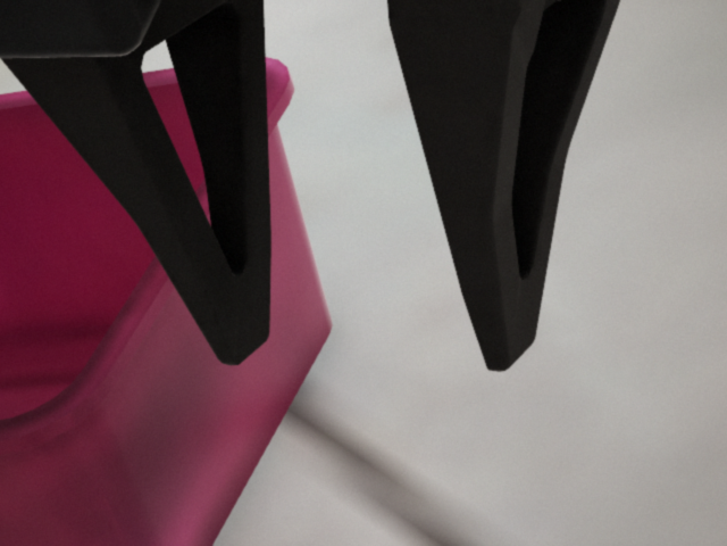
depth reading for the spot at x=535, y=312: 553 millimetres
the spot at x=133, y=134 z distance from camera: 536 millimetres
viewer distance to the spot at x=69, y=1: 436 millimetres
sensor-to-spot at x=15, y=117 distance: 751 millimetres
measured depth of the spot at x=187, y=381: 674 millimetres
